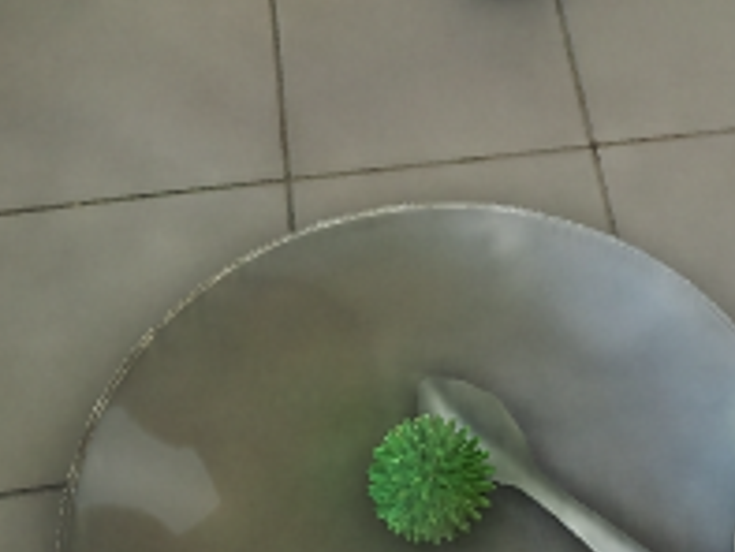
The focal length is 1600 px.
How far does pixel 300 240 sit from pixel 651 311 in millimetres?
116

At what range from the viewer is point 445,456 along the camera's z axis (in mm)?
470

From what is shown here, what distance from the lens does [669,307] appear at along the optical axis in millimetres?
507

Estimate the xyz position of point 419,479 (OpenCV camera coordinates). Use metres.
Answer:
(0.015, 0.058, 0.467)

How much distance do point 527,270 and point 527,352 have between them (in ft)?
0.088

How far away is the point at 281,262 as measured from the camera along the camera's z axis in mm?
525

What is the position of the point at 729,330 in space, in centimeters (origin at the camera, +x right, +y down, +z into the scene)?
(11.3, 1.7, 49.6)

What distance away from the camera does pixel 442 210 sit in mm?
530

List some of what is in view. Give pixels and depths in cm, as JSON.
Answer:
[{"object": "small green ball", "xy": [438, 460], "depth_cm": 46.6}]

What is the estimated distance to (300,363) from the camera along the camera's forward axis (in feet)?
1.708

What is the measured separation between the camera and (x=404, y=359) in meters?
0.525

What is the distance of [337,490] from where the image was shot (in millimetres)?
504

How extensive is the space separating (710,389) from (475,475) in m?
0.079

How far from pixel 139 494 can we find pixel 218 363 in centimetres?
4.9

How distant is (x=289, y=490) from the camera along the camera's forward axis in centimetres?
50.4
